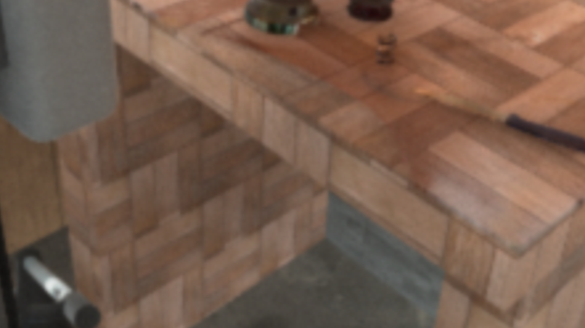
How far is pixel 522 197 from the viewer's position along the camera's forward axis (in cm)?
77.4

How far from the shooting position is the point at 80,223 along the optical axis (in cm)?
158.6

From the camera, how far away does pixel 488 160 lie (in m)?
0.816

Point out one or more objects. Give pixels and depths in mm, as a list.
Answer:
- serrated knife [581, 146]: 825 mm

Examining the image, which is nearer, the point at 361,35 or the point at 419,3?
the point at 361,35

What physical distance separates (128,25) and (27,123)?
0.306 meters

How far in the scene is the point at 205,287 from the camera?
184.6 cm

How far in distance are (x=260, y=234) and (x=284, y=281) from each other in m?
0.147

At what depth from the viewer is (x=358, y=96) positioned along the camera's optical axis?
0.895 metres

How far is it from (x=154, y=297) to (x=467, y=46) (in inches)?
38.08

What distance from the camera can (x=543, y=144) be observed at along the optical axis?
2.755 ft

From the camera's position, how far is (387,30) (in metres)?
1.010

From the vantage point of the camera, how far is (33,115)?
0.789 meters

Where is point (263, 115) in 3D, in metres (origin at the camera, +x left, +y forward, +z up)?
(0.029, 0.929, 0.052)

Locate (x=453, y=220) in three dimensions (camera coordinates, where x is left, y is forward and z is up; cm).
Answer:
(-14.3, 76.9, -5.0)

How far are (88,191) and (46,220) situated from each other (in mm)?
603

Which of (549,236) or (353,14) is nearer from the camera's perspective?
(549,236)
